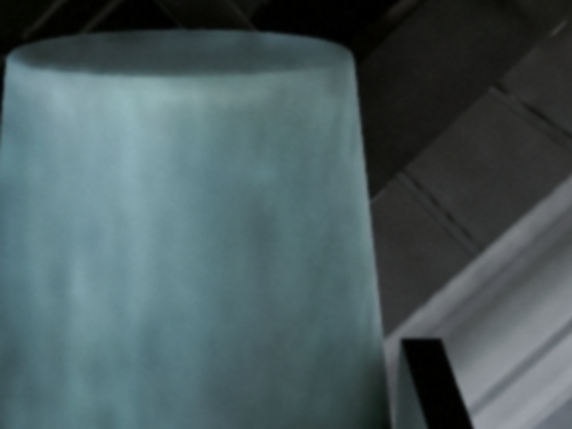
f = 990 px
* **camera range to the spot at (87, 11):** 0.211 m
* **dist the spot at (530, 187) to the spot at (87, 11):** 0.159 m
* **the spot at (275, 345) distance from viewpoint:** 0.142 m
* **shallower of the spot at (530, 187) and the spot at (43, 99):** the spot at (43, 99)
